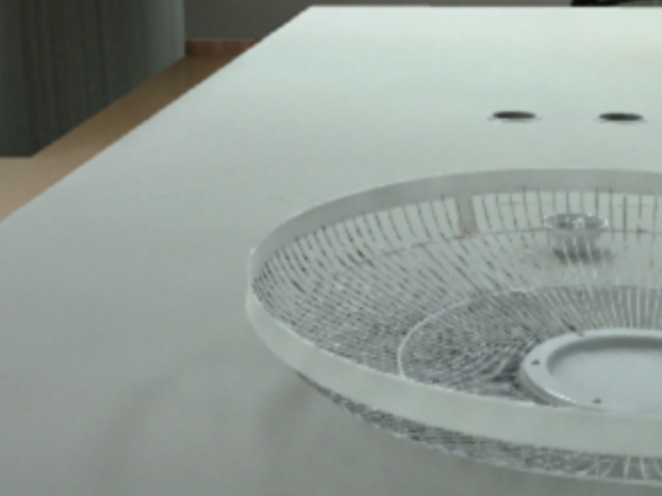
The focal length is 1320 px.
<question>Is pixel [401, 23] or is pixel [128, 235] the farther one from the camera?</question>
<answer>pixel [401, 23]</answer>
<question>I want the one farther from the camera, pixel [73, 306] or pixel [26, 224].</question>
<answer>pixel [26, 224]</answer>
<question>Tell me the distance from the viewpoint to pixel [492, 96]. Use feet. Roughly is fine. Number only.</question>
<answer>6</answer>
<question>which is nearer, pixel [606, 35] or pixel [387, 83]</question>
<answer>pixel [387, 83]</answer>
